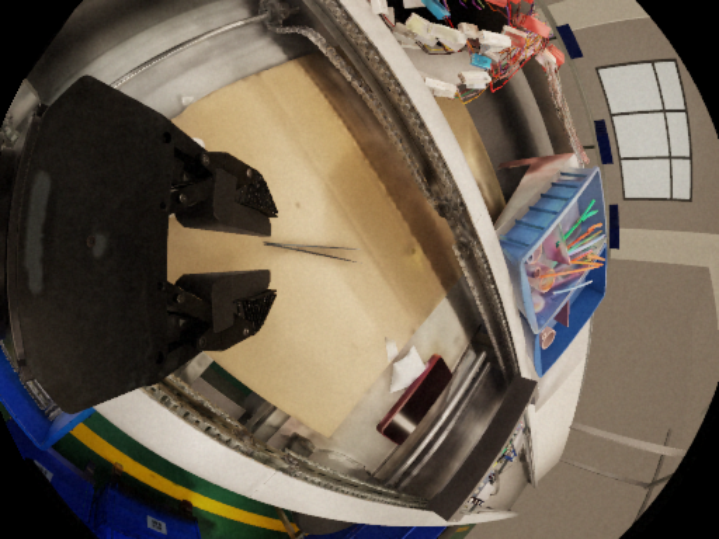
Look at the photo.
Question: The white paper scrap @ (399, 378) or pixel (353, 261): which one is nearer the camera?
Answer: Pixel (353, 261).

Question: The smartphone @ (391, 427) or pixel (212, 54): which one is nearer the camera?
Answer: Pixel (212, 54).

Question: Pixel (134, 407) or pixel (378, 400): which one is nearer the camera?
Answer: Pixel (134, 407).

